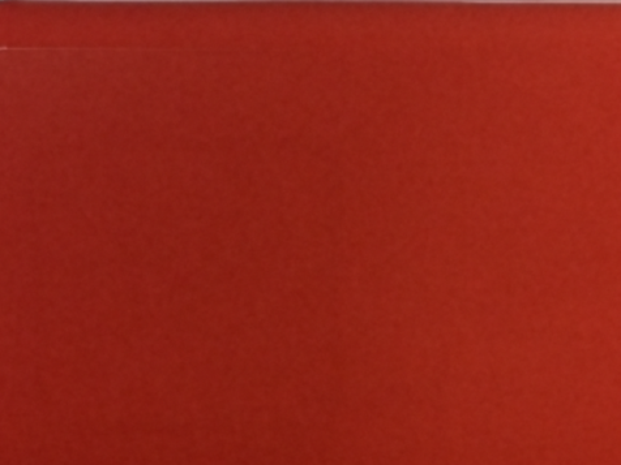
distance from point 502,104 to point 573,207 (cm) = 0.5
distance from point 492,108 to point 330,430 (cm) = 1.6
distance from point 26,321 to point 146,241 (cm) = 0.6
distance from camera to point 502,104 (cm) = 6.3
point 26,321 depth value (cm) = 6.6
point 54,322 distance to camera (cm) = 6.6
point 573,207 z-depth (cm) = 6.4
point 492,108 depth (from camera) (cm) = 6.3
